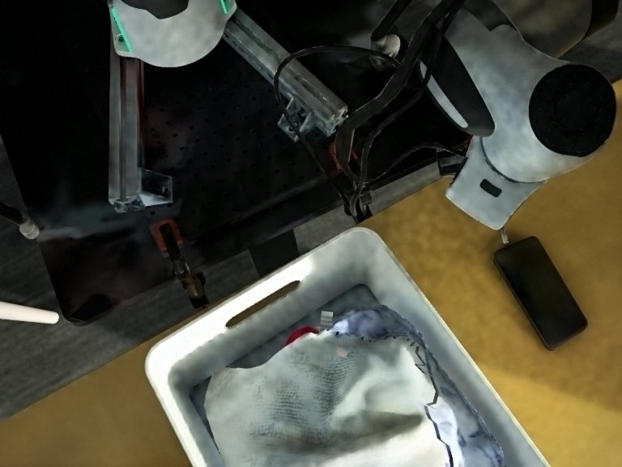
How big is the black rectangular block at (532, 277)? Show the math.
Actual span ≈ 13.9 cm
Edge pixels: (512, 244), (569, 340)
Span in pixels = sqrt((569 - 512)^2 + (340 - 244)^2) = 112 px
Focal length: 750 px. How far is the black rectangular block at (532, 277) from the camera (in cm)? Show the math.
Depth = focal length * actual span / span in pixels = 750 * 13.9 / 112 = 93.1 cm
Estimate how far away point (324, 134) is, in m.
1.048
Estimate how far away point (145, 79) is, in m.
1.119
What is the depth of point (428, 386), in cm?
77.0
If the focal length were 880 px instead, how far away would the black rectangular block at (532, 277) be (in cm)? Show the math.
Depth = focal length * actual span / span in pixels = 880 * 13.9 / 112 = 109.2 cm
